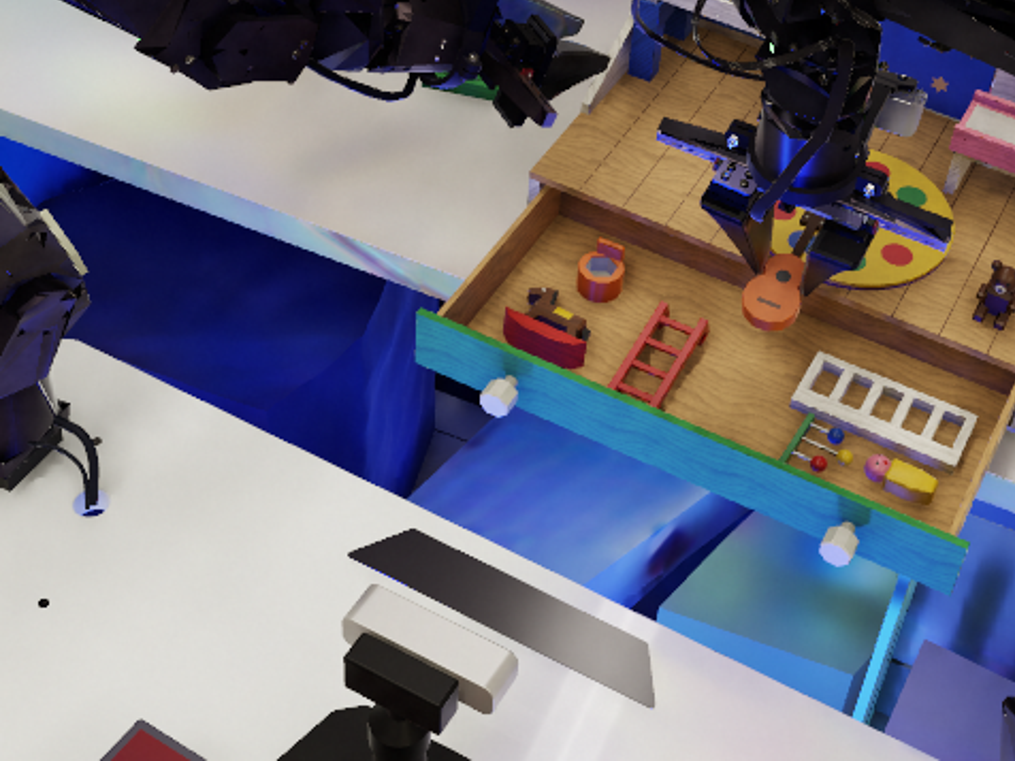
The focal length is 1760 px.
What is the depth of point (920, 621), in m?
1.604
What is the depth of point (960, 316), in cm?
105.1
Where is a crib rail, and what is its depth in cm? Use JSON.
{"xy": [915, 444], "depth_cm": 101.9}
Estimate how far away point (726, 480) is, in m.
0.982
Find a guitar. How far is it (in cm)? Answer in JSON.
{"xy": [783, 276], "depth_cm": 101.5}
